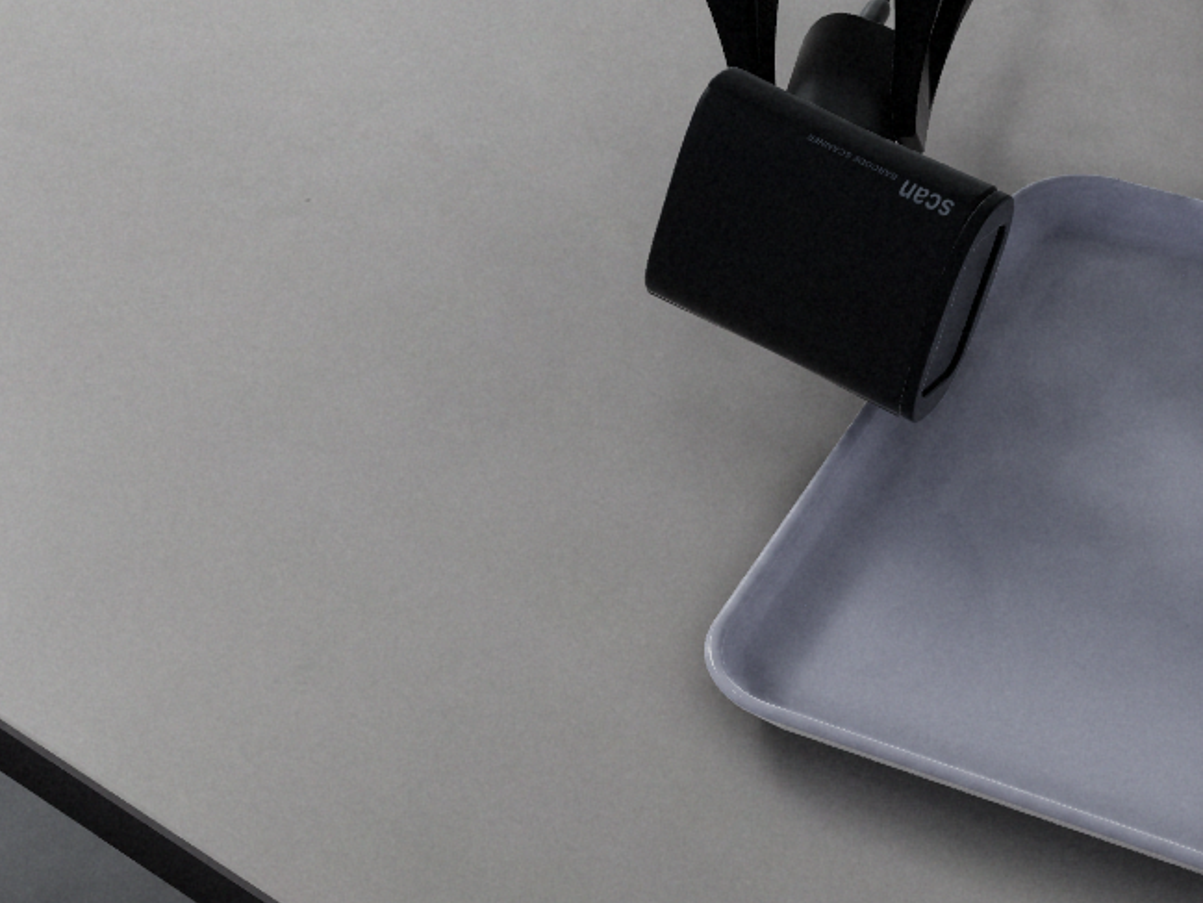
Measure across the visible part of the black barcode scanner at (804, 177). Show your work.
Physical size ≈ 9.7 cm
Endpoints: (689, 120), (997, 274)
Size in pixels = √((997 - 689)² + (274 - 120)²) = 344 px
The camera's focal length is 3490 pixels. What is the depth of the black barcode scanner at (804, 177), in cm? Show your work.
Depth = focal length · physical size / size in pixels = 3490 · 9.7 / 344 = 98.4 cm
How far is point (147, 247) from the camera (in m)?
1.144
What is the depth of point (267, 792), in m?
0.945
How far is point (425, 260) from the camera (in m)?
1.124
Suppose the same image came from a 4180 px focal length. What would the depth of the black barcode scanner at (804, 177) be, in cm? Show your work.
Depth = focal length · physical size / size in pixels = 4180 · 9.7 / 344 = 117.9 cm
